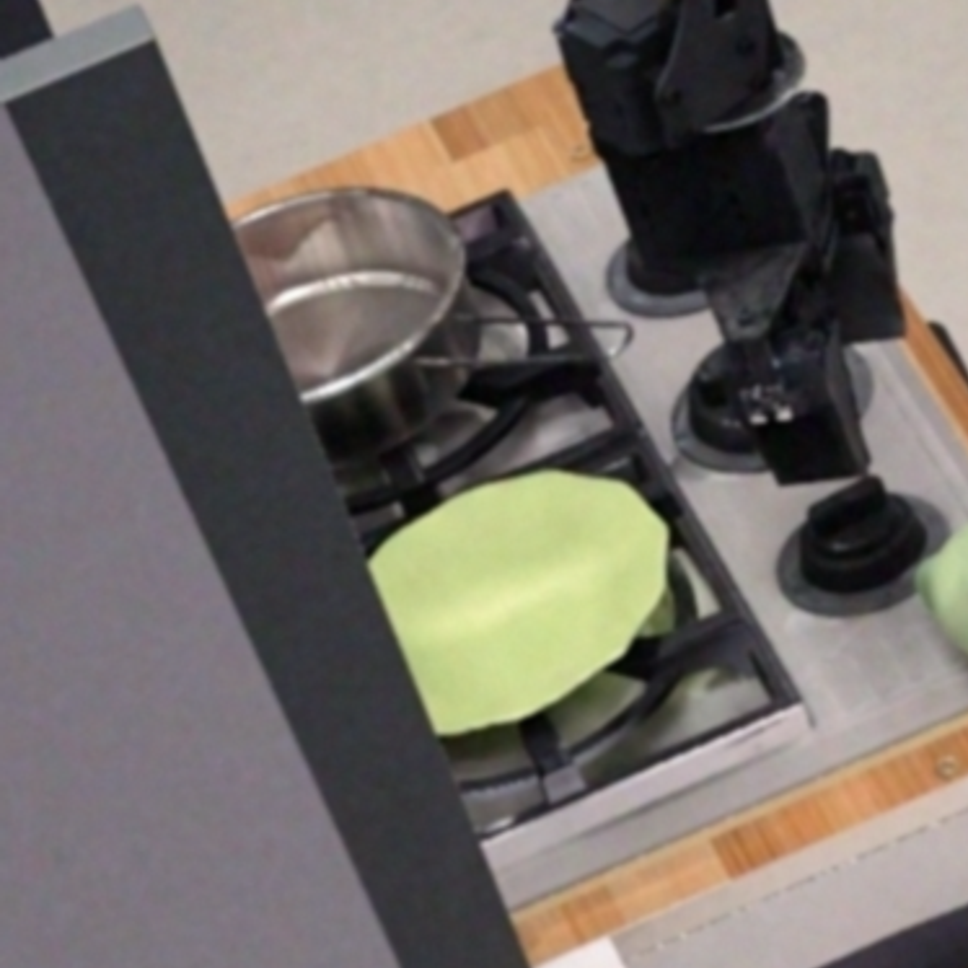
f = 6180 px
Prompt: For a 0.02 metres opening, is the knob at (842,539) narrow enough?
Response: No

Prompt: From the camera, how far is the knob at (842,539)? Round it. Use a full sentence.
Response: The knob at (842,539) has a depth from the camera of 1.7 metres.

